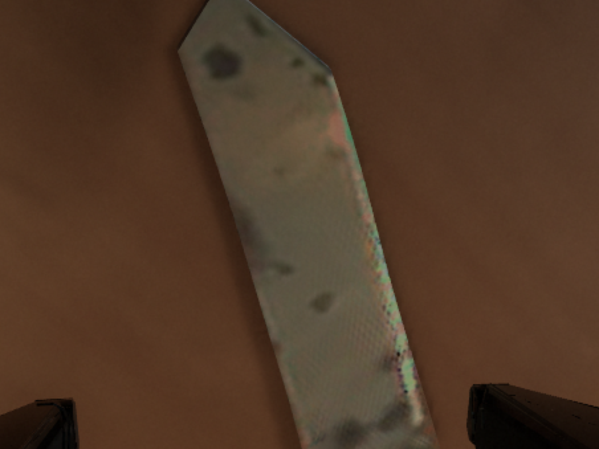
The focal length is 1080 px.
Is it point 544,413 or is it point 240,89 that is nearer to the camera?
point 544,413

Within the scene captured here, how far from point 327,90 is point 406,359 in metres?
0.044

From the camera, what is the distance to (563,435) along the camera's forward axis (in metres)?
0.079

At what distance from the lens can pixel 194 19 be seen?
4.86 inches

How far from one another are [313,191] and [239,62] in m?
0.020

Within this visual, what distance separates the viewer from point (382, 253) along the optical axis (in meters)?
0.145

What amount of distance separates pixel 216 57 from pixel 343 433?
0.063 metres

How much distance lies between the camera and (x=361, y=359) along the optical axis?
15.3 cm

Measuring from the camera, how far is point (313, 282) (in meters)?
0.144

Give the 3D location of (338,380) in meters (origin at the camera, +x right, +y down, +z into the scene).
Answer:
(0.006, 0.022, 0.154)

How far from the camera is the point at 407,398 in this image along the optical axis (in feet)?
0.520

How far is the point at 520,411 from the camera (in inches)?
3.50

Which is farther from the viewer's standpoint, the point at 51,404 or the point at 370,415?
the point at 370,415

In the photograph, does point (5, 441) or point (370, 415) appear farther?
point (370, 415)

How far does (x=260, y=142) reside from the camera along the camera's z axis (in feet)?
0.433

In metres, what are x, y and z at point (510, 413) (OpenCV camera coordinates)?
(0.018, 0.016, 0.091)

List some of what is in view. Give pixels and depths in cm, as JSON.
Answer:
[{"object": "flat pointed strip", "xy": [326, 262], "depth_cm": 14.3}]
